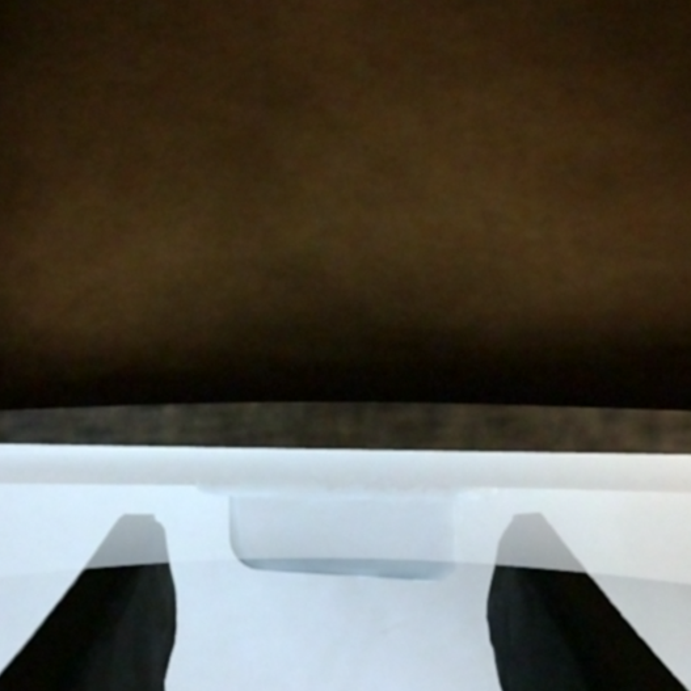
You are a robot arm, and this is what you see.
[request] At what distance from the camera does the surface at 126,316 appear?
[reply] 0.092 meters
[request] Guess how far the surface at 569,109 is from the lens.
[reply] 0.086 meters
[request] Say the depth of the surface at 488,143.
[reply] 0.087 meters
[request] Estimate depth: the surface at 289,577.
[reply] 0.239 meters
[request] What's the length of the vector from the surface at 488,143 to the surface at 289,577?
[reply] 0.201 meters
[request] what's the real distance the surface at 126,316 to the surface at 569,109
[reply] 0.075 meters
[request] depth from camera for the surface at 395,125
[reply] 0.090 meters
